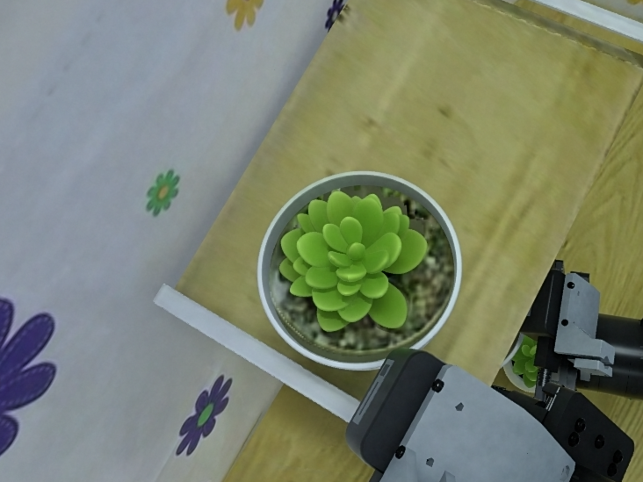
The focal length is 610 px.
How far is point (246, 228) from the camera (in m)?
0.380
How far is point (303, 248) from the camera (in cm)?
25.7
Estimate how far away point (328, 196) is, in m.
0.297
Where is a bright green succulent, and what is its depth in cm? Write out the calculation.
Position in the image: (363, 234)
Edges: (266, 313), (452, 226)
Size in pixels = √((452 − 266)² + (313 − 226)²) = 205 px
Actual size ≈ 9.2 cm
Depth = focal length × actual size ÷ size in pixels = 610 × 9.2 ÷ 205 = 27.4 cm
